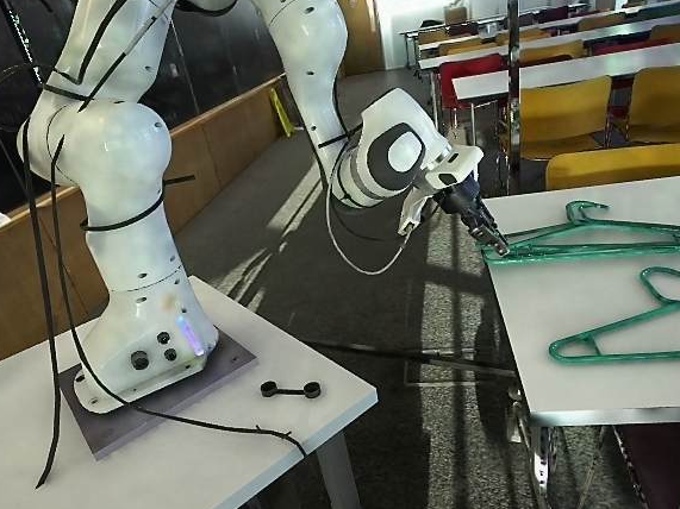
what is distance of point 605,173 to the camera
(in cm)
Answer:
Approximately 137.4 cm.
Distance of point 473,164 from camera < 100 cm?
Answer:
yes
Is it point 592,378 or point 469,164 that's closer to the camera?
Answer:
Point 592,378 is closer to the camera.
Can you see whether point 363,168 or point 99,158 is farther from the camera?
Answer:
Farther: point 363,168
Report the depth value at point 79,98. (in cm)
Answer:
Looks like 64.3 cm.
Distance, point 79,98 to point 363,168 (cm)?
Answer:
approx 39.1 cm
